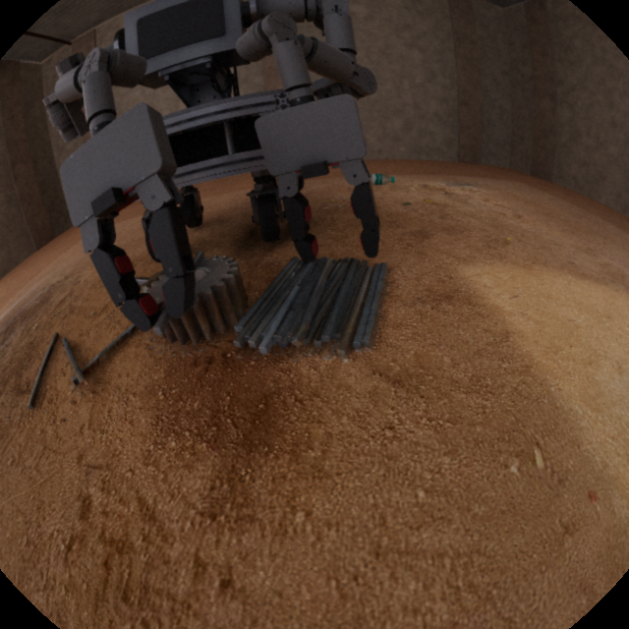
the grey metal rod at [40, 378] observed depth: 14.3 in
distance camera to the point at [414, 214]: 34.4 in
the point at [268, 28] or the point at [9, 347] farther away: The point at [9, 347]
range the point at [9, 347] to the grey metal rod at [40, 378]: 13.9 in
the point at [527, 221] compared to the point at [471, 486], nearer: The point at [471, 486]
